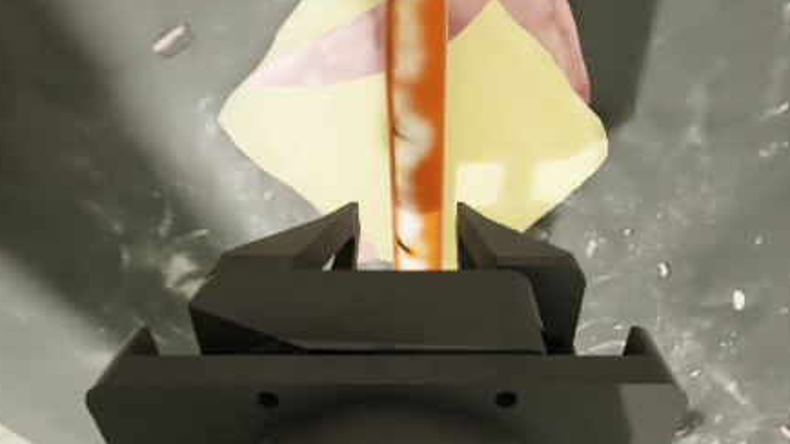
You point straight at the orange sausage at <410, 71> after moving zero centimetres to the right and five centimetres up.
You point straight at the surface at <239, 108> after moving seven centimetres to the left and three centimetres up.
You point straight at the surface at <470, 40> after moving three centimetres to the right and six centimetres up.
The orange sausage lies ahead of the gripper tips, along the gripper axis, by one centimetre.
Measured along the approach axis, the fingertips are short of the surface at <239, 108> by three centimetres.
